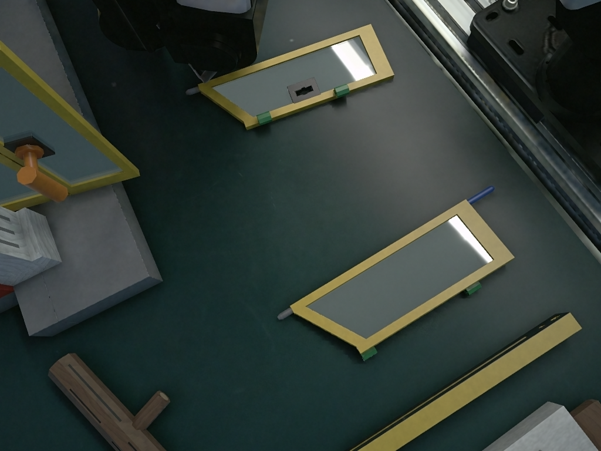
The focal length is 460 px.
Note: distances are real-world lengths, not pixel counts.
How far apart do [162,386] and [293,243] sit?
15.3 centimetres

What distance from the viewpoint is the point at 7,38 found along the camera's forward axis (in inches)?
16.33

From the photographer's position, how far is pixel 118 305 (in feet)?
1.249

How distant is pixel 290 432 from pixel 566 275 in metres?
0.248

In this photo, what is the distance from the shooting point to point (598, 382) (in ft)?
1.128

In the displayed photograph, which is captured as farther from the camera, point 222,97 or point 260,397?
point 222,97

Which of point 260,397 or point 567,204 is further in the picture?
point 567,204

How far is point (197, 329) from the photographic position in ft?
1.220

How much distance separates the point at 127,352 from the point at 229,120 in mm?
215

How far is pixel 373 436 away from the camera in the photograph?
0.337 meters

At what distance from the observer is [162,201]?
1.314ft

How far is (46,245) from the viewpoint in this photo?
34.8 centimetres

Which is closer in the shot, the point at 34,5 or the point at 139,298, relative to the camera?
the point at 139,298

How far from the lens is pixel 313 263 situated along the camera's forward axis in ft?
1.243

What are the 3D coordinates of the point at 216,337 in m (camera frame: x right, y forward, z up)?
(-0.068, 0.369, -0.090)

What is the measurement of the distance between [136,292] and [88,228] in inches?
2.49

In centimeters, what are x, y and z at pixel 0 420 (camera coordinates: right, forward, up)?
(-23.7, 36.4, -15.4)
